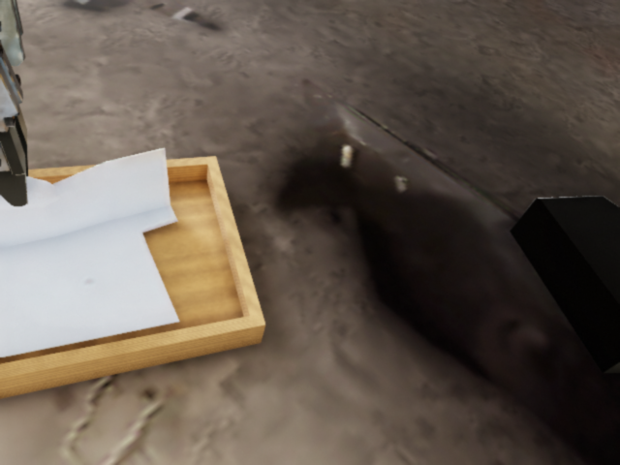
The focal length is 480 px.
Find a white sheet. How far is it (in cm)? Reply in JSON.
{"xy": [68, 244], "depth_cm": 31.5}
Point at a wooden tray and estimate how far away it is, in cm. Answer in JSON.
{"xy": [115, 352], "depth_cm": 26.4}
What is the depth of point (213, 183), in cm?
35.7
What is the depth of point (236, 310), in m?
0.31
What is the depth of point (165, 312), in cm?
30.1
